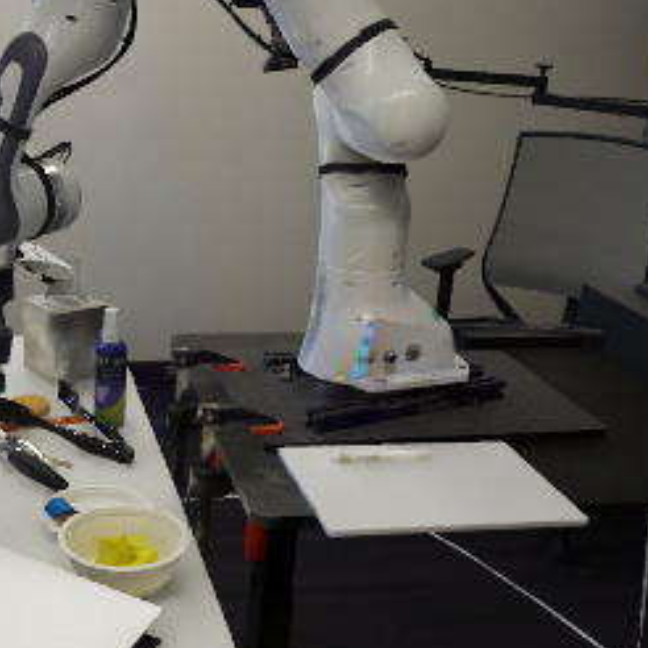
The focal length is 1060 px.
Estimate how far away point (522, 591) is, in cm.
267.9
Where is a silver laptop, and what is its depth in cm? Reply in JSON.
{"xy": [43, 630], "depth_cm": 109.4}
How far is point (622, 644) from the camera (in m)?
2.488
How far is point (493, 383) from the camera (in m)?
1.420
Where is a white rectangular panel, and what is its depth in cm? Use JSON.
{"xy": [404, 496], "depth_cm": 116.4}
